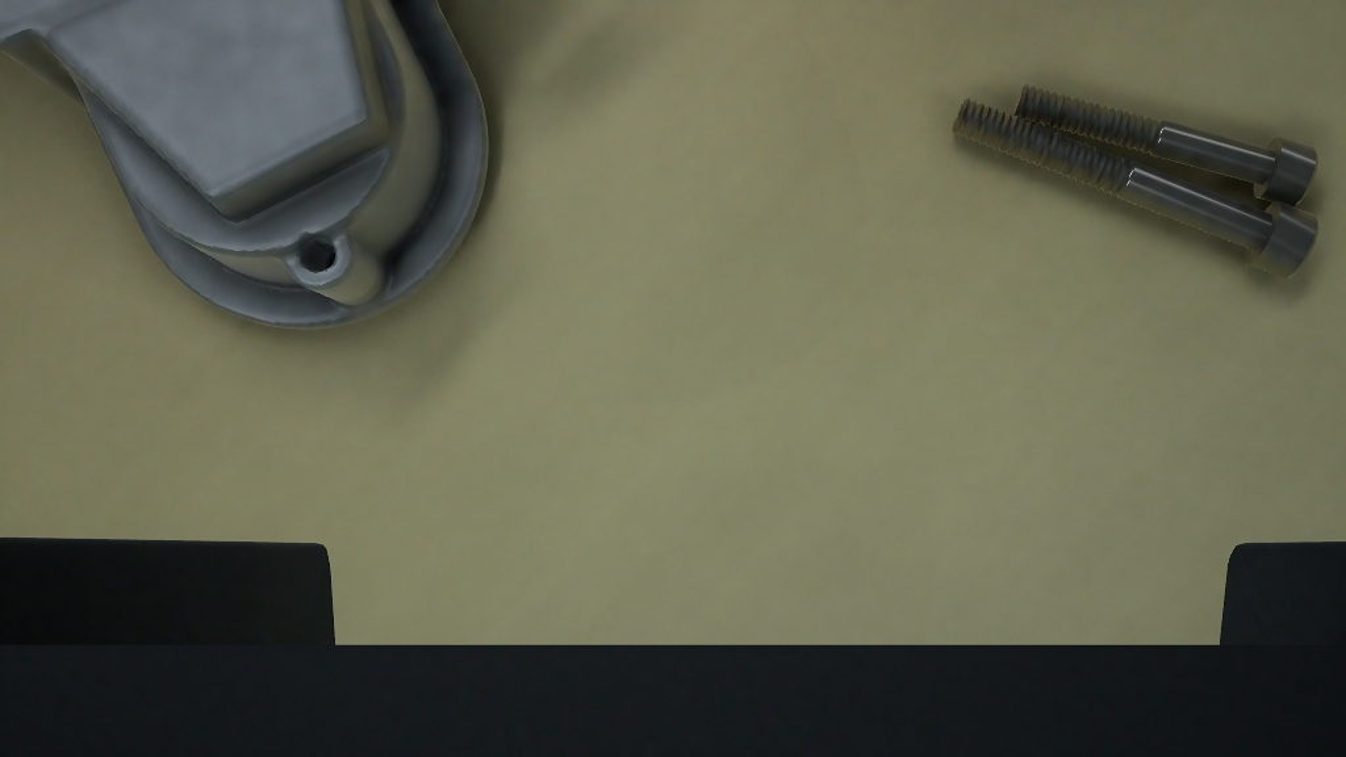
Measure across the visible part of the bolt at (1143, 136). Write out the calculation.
Real span ≈ 4.0 cm
Edges: (1014, 104), (1314, 179)
Apparent span = √((1314 - 1014)² + (179 - 104)²) = 309 px
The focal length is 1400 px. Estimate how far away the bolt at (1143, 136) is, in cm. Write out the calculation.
Depth = focal length · real span / apparent span = 1400 · 4.0 / 309 = 18.1 cm
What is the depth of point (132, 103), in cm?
16.0
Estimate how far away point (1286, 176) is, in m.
0.185
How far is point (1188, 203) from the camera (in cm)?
18.7
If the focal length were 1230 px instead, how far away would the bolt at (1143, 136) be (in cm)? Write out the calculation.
Depth = focal length · real span / apparent span = 1230 · 4.0 / 309 = 15.9 cm
